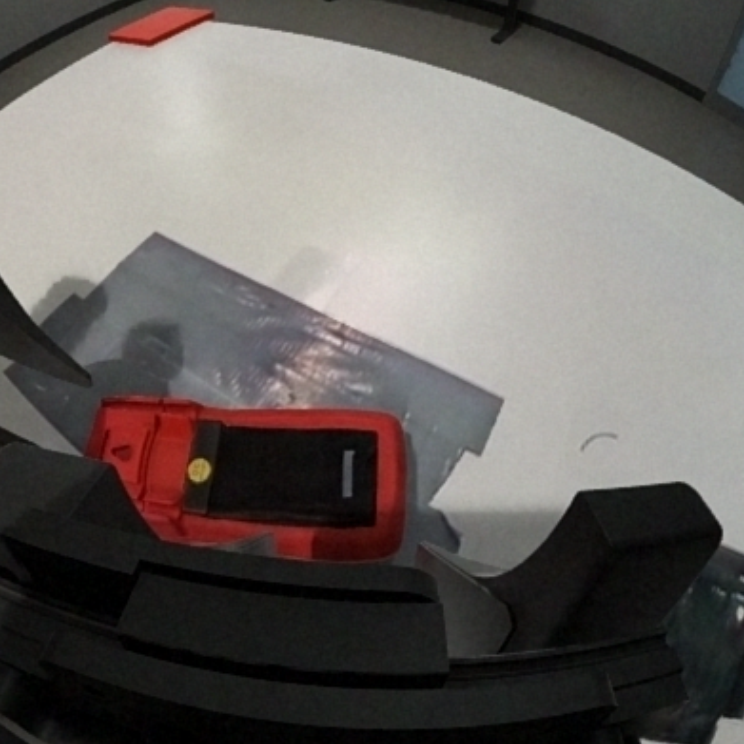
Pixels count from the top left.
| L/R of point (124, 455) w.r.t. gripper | Left. |
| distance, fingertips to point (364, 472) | 6 cm. |
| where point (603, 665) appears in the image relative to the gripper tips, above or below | Below. |
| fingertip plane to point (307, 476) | 6 cm. |
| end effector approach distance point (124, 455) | 6 cm. |
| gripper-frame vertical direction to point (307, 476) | Down. |
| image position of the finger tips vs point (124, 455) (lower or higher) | Lower. |
